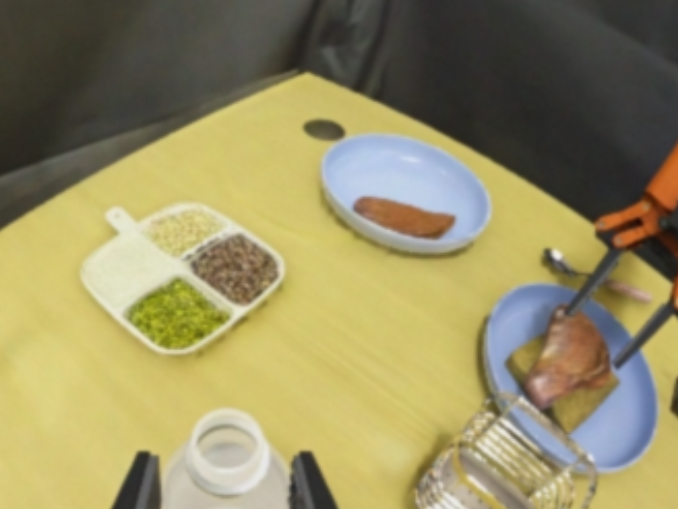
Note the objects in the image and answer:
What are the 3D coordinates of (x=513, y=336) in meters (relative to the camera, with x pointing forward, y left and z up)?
(0.488, -0.183, -0.077)

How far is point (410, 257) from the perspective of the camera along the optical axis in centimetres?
54.5

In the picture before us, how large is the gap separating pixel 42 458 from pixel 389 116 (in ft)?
2.22

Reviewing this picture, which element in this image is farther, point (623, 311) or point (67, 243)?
point (623, 311)

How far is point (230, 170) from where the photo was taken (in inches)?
23.78

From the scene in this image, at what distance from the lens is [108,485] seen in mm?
309

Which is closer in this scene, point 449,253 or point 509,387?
point 509,387

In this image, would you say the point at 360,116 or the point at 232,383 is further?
the point at 360,116

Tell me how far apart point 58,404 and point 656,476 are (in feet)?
1.89

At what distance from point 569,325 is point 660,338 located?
0.20 meters

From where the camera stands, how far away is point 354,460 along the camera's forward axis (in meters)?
0.37

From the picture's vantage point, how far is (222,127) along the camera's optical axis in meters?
0.68

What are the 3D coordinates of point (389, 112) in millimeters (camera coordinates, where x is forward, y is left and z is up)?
(787, -88, 229)

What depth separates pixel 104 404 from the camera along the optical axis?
0.35m

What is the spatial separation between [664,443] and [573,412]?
14.8 centimetres

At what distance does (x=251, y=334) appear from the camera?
0.43 m

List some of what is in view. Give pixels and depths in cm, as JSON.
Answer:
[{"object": "brown steak", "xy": [571, 371], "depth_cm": 42.3}, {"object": "bottle", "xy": [232, 460], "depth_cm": 24.3}, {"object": "metal wire basket", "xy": [464, 495], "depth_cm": 34.8}, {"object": "blue plate", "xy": [426, 178], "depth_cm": 65.8}, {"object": "white divided dish", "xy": [182, 265], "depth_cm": 45.2}]

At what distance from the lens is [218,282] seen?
448mm
